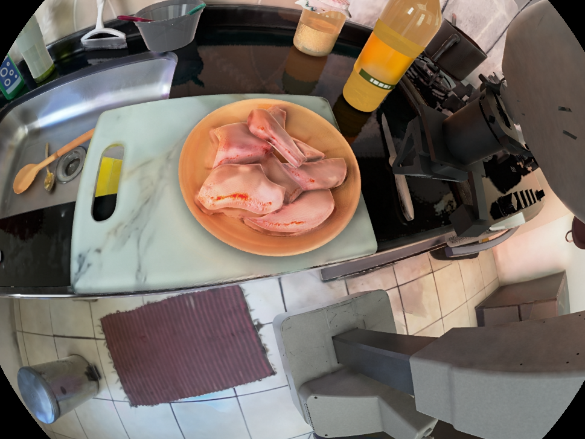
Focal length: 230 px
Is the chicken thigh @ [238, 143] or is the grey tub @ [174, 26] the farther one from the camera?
The grey tub is further away.

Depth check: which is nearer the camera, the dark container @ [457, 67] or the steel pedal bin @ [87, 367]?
That's the dark container.

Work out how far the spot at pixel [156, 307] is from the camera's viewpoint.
Maybe 878 mm.

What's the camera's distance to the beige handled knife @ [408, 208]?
It's 286 mm away.

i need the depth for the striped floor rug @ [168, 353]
Estimated at 817 mm.

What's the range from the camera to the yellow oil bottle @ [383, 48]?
Roughly 232 mm.

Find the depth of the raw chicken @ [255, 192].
The camera is 193 mm from the raw chicken @ [255, 192].

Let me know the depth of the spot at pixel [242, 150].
That's 212 mm.

